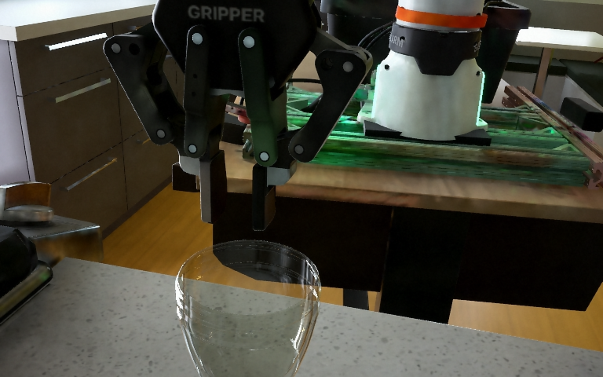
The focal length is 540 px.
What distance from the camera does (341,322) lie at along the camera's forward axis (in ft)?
1.270

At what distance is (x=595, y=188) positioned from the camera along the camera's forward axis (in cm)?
72.2

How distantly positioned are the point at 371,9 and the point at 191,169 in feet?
2.159

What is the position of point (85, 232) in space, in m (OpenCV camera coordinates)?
(-0.190, 0.038, 0.480)

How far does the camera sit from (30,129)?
161.9 cm

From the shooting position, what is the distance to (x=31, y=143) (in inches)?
64.36

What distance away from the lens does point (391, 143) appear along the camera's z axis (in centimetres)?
72.4

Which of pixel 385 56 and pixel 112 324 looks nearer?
pixel 112 324

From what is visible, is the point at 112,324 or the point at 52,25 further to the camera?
the point at 52,25

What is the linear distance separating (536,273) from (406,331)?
0.443 m

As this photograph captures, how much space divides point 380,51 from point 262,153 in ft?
2.261

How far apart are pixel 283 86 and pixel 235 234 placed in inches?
19.39

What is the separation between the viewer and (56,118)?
5.690ft

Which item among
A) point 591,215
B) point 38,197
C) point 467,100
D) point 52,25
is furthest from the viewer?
point 52,25

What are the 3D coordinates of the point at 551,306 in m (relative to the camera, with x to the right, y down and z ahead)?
(0.352, 0.166, 0.766)

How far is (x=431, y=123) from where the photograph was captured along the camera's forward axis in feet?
2.381

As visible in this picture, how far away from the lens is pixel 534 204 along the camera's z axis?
2.206 ft
